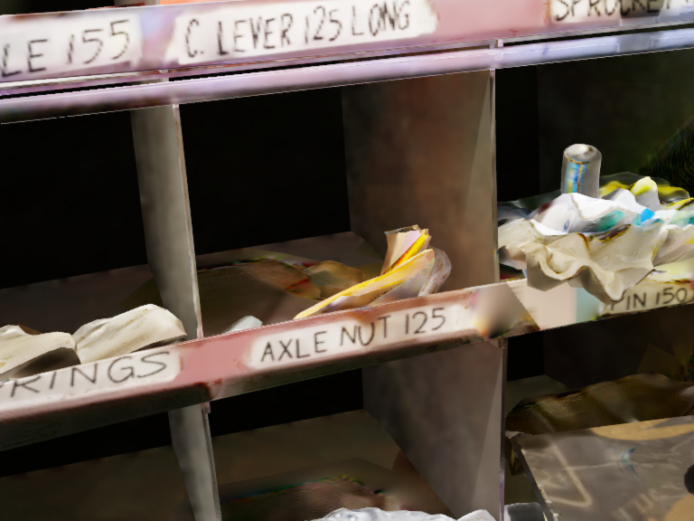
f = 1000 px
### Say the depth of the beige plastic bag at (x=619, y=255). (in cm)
74.0 cm

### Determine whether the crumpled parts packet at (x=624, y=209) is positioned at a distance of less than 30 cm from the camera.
no

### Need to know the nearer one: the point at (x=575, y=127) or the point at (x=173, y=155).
the point at (x=173, y=155)

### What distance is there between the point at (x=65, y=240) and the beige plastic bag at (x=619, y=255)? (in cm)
58.8 cm

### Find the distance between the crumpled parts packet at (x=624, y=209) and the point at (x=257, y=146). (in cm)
48.1 cm

